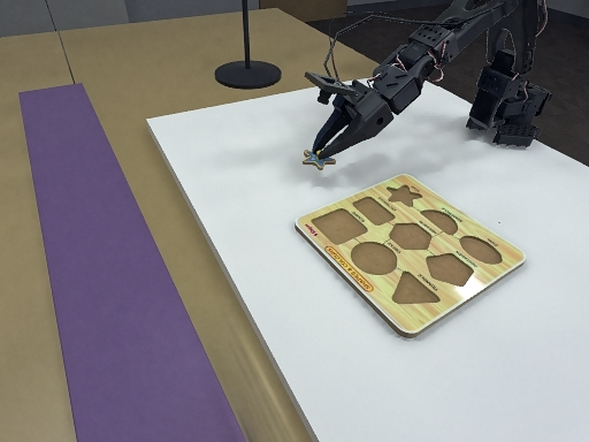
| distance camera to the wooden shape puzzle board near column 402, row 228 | 47 cm |
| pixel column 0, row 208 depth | 52 cm |
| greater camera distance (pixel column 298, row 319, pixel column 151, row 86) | Pixel column 151, row 86 |
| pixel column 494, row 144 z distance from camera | 64 cm |
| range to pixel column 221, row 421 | 32 cm |
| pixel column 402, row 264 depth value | 42 cm |
